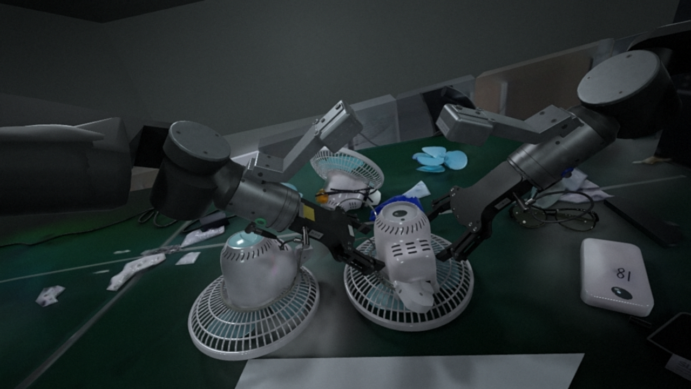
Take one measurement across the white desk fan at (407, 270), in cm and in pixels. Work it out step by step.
Physical size ≈ 18.7 cm
Opposite edges: (397, 201), (416, 331)
Size in the image = √((416 − 397)² + (331 − 201)²) = 131 px
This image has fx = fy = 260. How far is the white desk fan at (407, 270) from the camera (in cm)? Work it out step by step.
Distance from the camera = focal length × physical size ÷ size in the image = 260 × 18.7 ÷ 131 = 37.1 cm
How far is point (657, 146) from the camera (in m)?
0.638
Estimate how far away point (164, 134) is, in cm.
27.2
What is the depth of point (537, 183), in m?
0.305
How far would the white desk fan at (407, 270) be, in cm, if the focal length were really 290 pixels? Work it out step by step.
Distance from the camera = focal length × physical size ÷ size in the image = 290 × 18.7 ÷ 131 = 41.4 cm
